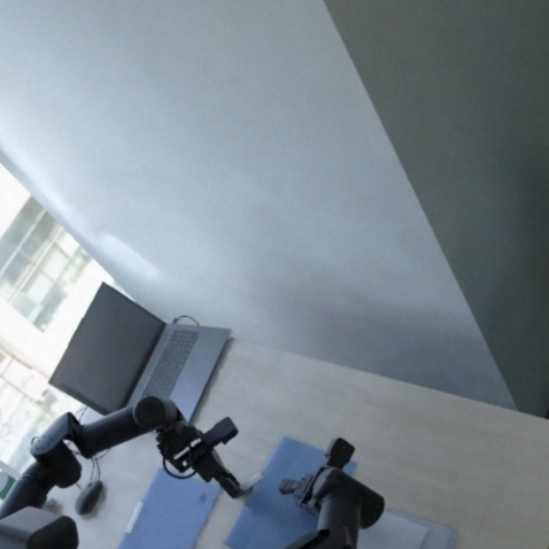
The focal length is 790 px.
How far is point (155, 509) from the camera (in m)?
2.13
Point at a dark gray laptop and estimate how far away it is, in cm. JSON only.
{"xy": [97, 362], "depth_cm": 235.9}
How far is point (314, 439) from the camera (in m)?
1.99
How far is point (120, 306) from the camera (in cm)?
241.6
